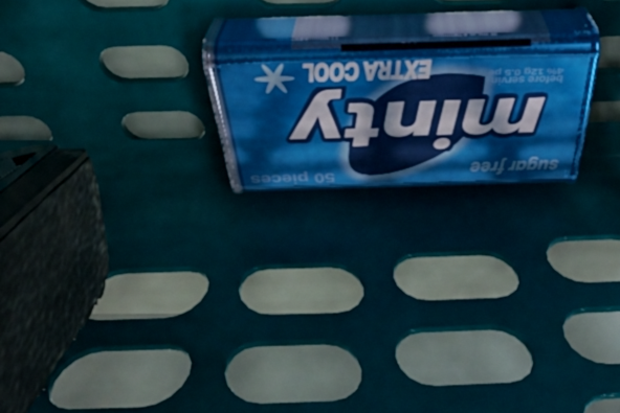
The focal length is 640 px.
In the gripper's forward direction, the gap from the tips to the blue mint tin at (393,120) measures 44 millimetres.
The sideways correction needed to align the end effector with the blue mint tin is 6 millimetres to the left.
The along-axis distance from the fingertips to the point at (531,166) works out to 48 millimetres.
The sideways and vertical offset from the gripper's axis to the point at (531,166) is 24 millimetres to the right and 16 millimetres down.
